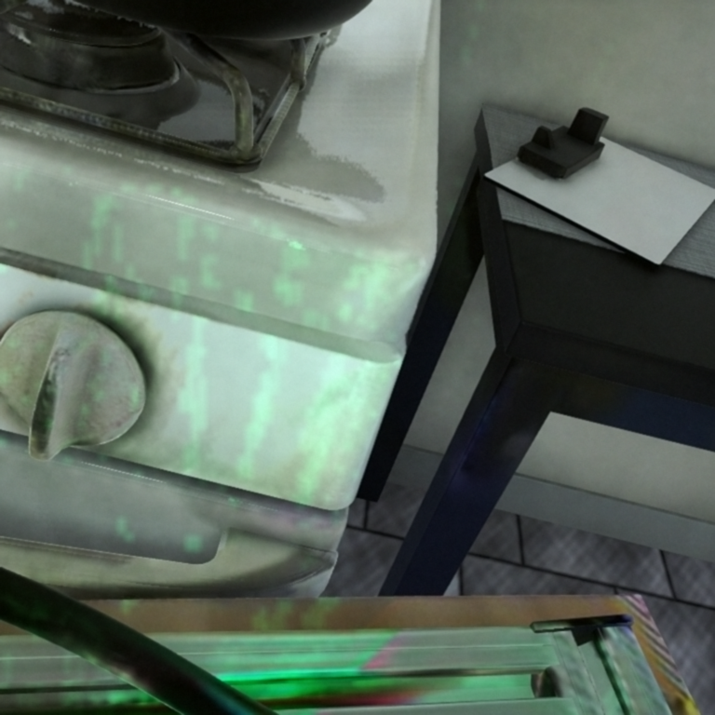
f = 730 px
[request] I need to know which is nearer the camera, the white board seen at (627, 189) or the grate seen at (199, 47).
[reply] The grate.
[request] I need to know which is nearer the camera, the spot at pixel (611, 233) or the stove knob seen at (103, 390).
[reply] The stove knob seen at (103, 390).
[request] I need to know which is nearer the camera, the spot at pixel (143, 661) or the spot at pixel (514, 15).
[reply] The spot at pixel (143, 661).
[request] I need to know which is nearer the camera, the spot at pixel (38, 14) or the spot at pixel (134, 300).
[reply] The spot at pixel (134, 300).
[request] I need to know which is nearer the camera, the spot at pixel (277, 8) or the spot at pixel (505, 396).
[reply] The spot at pixel (277, 8).
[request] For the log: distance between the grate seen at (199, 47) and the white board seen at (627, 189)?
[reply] 67.0 cm.
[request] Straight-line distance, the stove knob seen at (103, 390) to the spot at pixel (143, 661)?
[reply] 14.9 cm.
